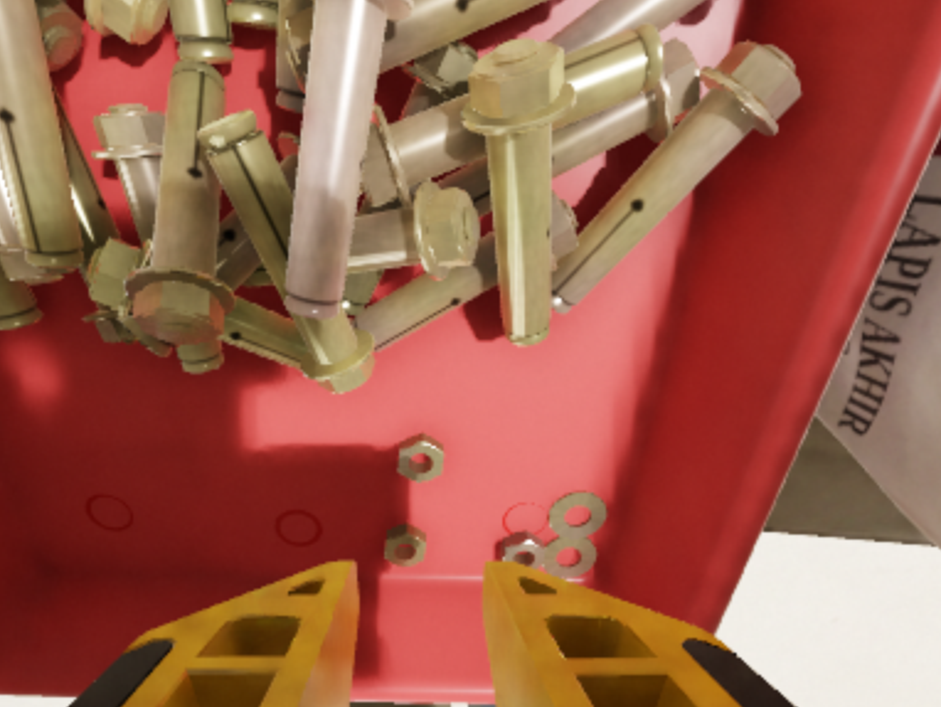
The forward offset of the point at (543, 415) from the gripper's fingertips along the gripper's pointing direction is 0.062 metres.
To reach the point at (912, 158), the hand has to go right.
The remaining forward travel before the fingers are even with the point at (641, 232) is 0.047 metres.
To bring the tool in line with the point at (543, 415), nudge it right.
In the wrist camera view, aligning the jaws with the point at (641, 232) takes a move of 0.049 metres right and 0.057 metres up.
